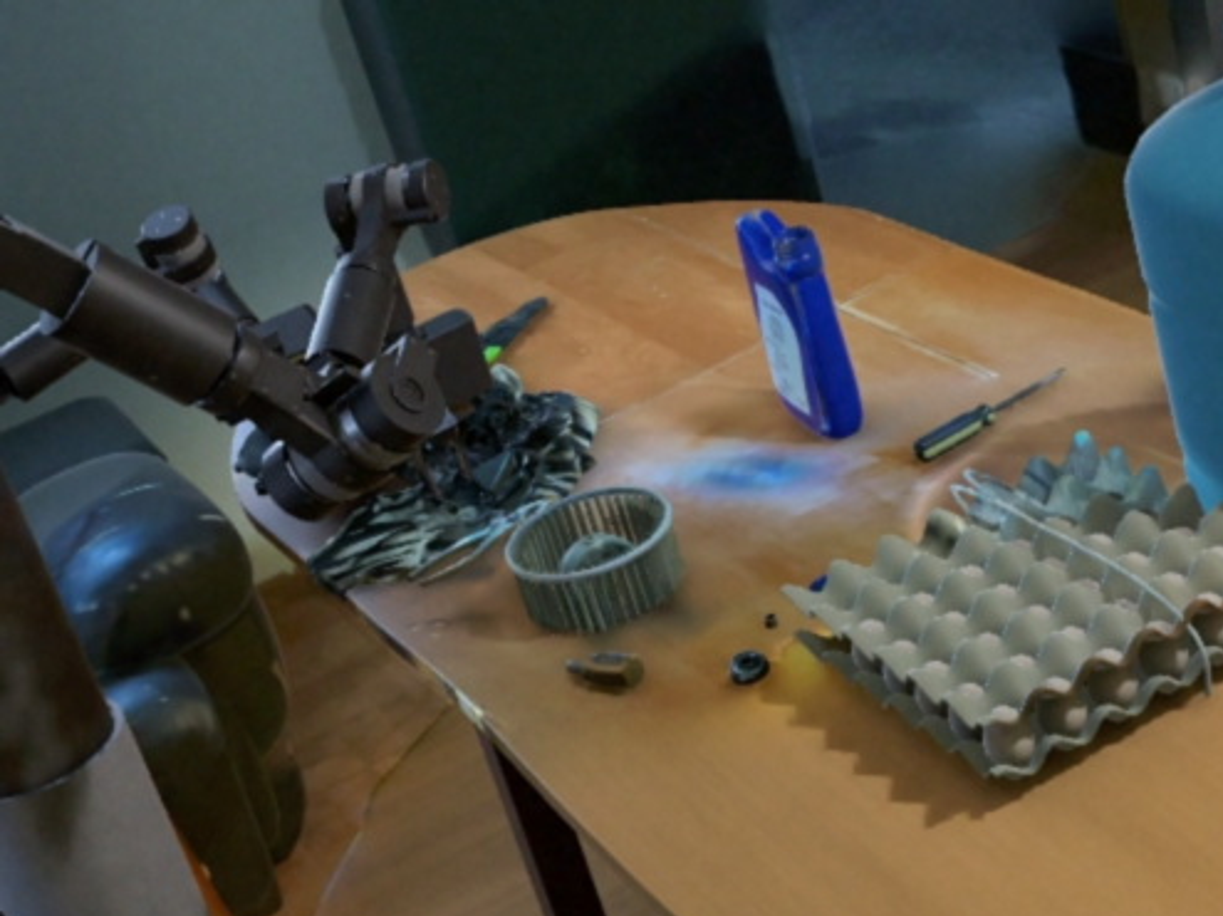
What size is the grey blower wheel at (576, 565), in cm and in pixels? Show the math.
Real span ≈ 14.4 cm
Edge pixels: (517, 583), (675, 536)
Apparent span = √((675 − 517)² + (583 − 536)²) = 165 px
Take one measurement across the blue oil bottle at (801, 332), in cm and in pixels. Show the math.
Real span ≈ 22.1 cm
Edge pixels: (767, 210), (831, 438)
Apparent span = √((831 − 767)² + (438 − 210)²) = 237 px
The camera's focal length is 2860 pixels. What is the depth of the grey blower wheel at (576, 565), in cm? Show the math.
Depth = focal length × real span / apparent span = 2860 × 14.4 / 165 = 249.6 cm
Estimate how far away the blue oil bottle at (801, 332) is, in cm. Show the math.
Depth = focal length × real span / apparent span = 2860 × 22.1 / 237 = 266.7 cm
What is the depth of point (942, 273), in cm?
297.6
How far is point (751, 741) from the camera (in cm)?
228.2
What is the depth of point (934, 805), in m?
2.140
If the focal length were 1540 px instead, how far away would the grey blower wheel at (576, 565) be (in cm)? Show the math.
Depth = focal length × real span / apparent span = 1540 × 14.4 / 165 = 134.4 cm
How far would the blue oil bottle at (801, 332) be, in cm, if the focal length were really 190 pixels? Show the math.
Depth = focal length × real span / apparent span = 190 × 22.1 / 237 = 17.7 cm
